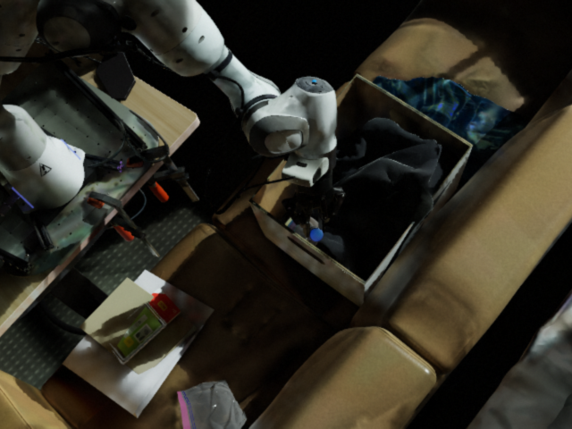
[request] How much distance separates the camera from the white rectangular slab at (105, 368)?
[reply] 1.6 metres
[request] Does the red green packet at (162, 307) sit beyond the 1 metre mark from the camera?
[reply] Yes
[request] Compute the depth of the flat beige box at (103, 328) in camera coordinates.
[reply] 1.6 metres
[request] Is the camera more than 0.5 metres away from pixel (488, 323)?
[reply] Yes
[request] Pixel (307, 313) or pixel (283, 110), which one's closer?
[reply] Pixel (283, 110)
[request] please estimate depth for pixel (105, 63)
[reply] 1.7 metres
